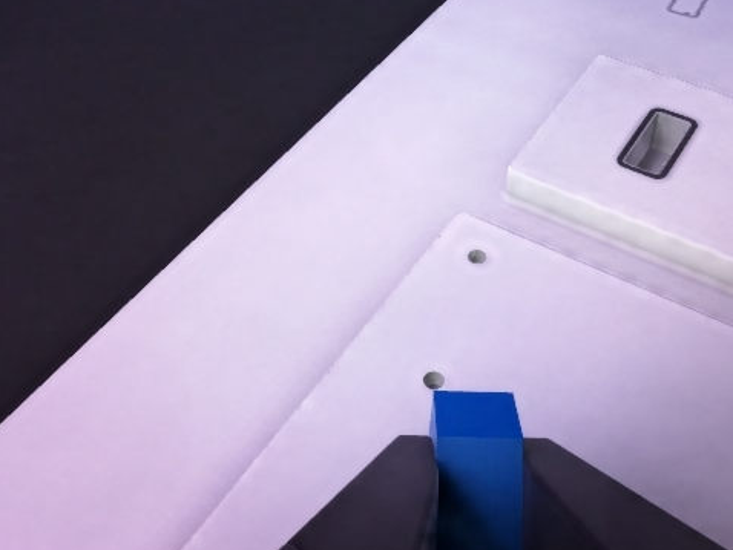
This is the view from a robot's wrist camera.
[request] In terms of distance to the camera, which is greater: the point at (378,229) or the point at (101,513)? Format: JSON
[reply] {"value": "point at (378,229)"}
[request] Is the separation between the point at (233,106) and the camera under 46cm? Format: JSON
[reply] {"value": true}
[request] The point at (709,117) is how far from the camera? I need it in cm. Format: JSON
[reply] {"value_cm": 20.5}
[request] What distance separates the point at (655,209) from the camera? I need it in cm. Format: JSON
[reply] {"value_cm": 18.7}
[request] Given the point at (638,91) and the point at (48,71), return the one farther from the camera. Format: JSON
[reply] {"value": "point at (48,71)"}
